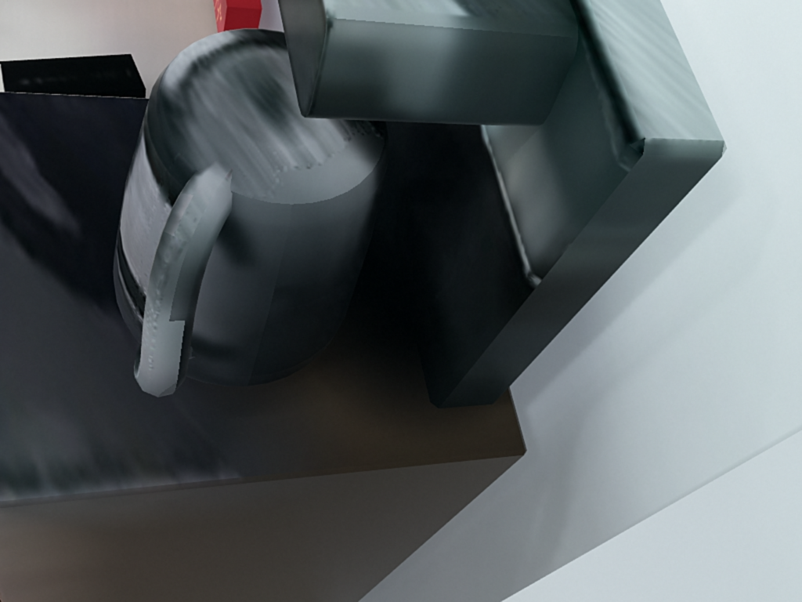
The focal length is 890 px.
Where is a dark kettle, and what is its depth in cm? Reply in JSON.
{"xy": [236, 161], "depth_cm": 42.3}
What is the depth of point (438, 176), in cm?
56.2
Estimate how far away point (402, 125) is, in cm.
62.1
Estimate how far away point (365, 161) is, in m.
0.45
